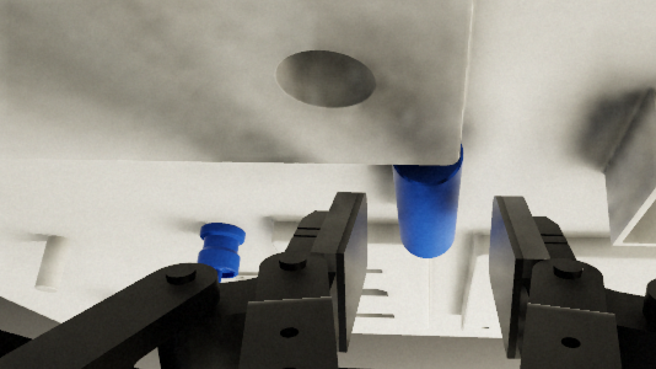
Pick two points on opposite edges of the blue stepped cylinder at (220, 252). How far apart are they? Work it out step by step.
Actual size: about 1.2 cm
Endpoints: (202, 248), (239, 256)
Size in the image = sqrt((239 - 202)^2 + (256 - 248)^2) = 38 px
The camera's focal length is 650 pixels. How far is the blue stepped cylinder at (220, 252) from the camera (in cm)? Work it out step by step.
Distance = focal length * actual size / size in the image = 650 * 1.2 / 38 = 20.5 cm
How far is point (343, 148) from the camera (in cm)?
13.2
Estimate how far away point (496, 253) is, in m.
0.146
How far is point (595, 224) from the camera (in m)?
0.199
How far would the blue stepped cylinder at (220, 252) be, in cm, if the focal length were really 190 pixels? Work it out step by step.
Distance = focal length * actual size / size in the image = 190 * 1.2 / 38 = 6.0 cm
